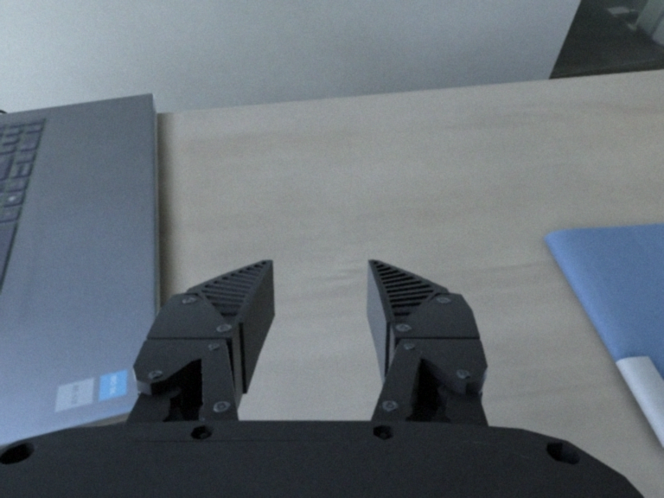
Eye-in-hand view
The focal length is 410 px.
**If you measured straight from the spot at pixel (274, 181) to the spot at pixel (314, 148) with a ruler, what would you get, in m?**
0.061 metres

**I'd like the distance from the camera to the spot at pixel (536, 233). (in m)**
0.350 metres

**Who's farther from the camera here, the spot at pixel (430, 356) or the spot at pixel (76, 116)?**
the spot at pixel (76, 116)

